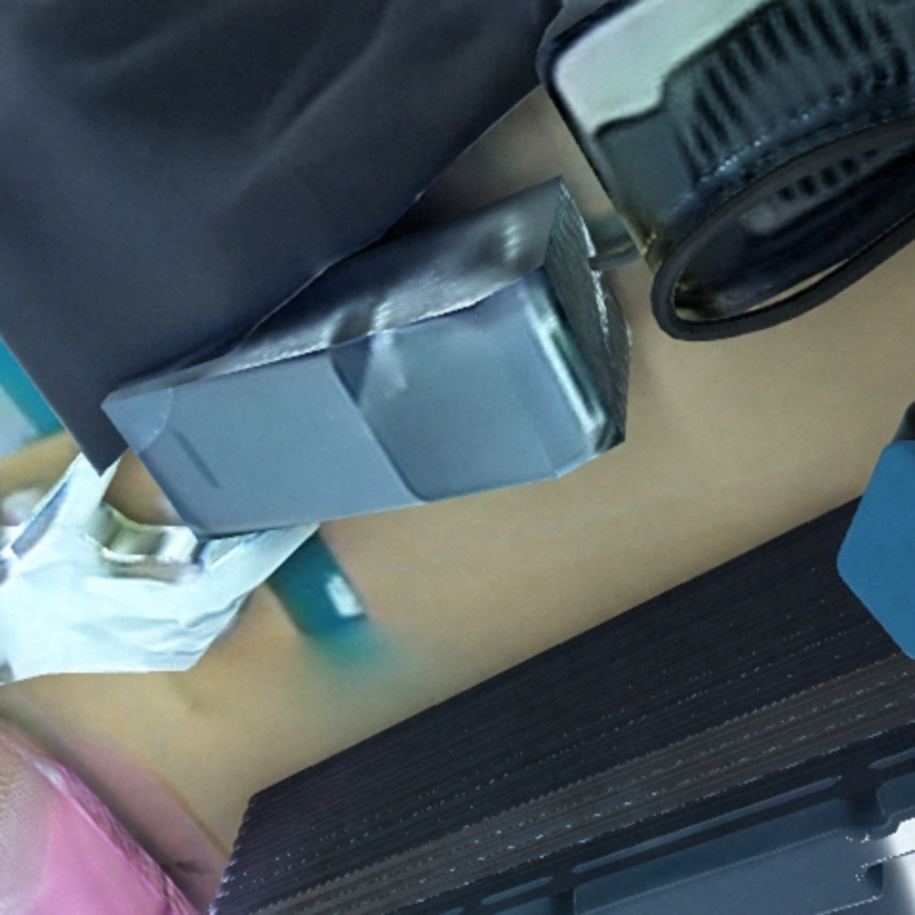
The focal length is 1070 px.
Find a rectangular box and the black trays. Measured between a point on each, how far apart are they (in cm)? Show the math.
Rectangular box: at (254, 445), depth ≈ 28.2 cm
Black trays: at (738, 702), depth ≈ 28.6 cm
Difference in the image plane ≈ 14.6 cm
Depth difference = 28.6 - 28.2 = 0.4 cm
Total distance = √(difference in the image plane² + depth difference²) = √(14.6² + 0.4²) = 14.6 cm
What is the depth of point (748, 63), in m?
0.21
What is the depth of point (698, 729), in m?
0.29
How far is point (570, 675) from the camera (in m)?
0.35
